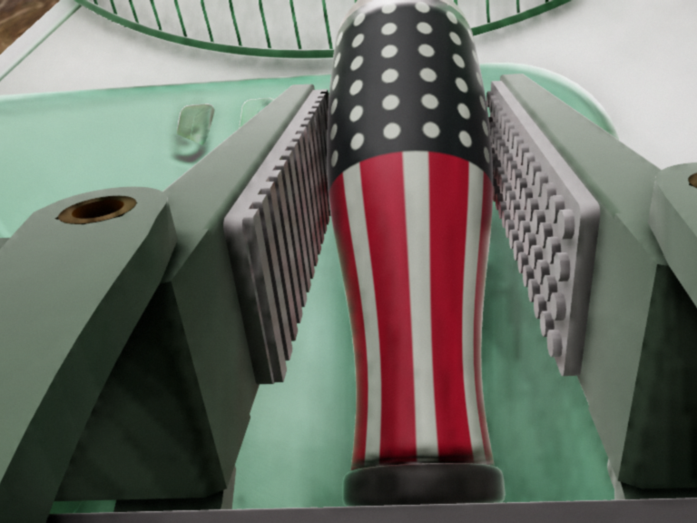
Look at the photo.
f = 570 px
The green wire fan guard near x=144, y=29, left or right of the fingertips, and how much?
Left: 10.1 cm.
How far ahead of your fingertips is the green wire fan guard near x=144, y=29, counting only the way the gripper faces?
11.7 cm.
